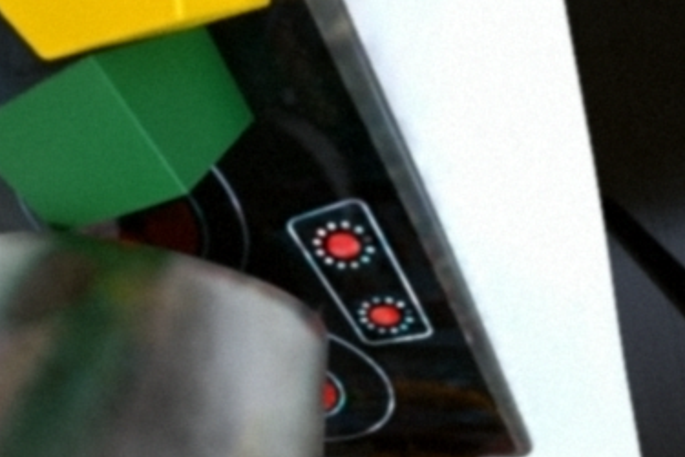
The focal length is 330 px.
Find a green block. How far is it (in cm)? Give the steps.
Position in the image: (136, 128)
Endpoints: (74, 62), (150, 206)
Size in the image = sqrt((150 - 74)^2 + (206 - 62)^2) = 163 px
True size: about 2.6 cm
Depth = focal length * true size / size in the image = 330 * 2.6 / 163 = 5.3 cm
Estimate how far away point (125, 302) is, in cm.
6.2
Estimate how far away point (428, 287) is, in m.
0.12
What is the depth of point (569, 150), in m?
0.09
